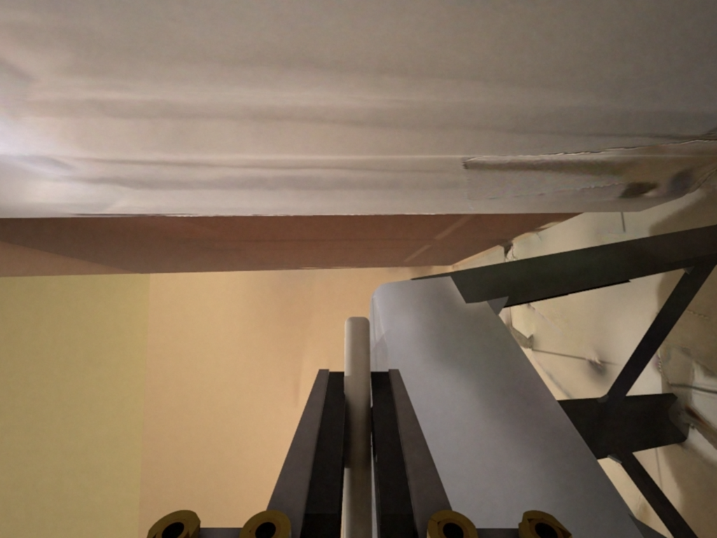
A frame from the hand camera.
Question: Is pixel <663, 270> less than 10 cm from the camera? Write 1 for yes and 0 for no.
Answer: 0

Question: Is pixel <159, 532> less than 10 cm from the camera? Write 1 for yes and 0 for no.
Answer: 1

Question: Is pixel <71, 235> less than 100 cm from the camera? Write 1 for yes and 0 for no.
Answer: 1

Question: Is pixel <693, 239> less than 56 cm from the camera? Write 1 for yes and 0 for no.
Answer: 1

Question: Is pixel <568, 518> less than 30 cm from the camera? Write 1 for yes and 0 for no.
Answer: 1

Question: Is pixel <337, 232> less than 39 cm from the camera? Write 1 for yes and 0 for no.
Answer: 0

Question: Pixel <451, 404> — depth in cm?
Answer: 17.3 cm

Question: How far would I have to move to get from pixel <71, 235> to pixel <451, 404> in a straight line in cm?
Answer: 84.6 cm

